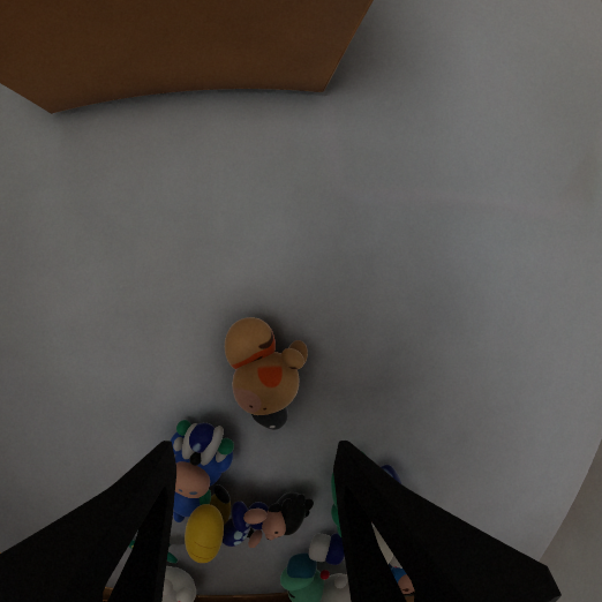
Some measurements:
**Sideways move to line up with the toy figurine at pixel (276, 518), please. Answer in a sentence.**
In the left-right direction, the toy figurine at pixel (276, 518) is displaced from the claw by 1.2 cm right.

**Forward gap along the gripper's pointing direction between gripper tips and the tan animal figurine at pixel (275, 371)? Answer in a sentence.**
Along the gripper's pointing direction, the tan animal figurine at pixel (275, 371) lies ahead of the fingertips by 5.5 cm.

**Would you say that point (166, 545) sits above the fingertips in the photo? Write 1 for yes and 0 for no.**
0.

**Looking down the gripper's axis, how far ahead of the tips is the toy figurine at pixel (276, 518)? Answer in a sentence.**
The fingertips would come level with the toy figurine at pixel (276, 518) after a forward move of 4.0 cm.

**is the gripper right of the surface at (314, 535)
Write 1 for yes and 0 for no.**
0

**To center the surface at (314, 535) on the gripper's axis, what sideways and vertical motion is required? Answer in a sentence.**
To line the gripper up with the surface at (314, 535) in its own frame, it should move 4.2 cm right and 14.1 cm down.

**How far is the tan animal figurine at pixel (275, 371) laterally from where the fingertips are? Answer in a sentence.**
The lateral shift required before the jaws line up with the tan animal figurine at pixel (275, 371) is 0.9 cm right.

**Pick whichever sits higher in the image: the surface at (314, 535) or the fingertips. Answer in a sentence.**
The fingertips are higher in the image.

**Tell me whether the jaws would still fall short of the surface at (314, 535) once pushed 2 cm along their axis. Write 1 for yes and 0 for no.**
1

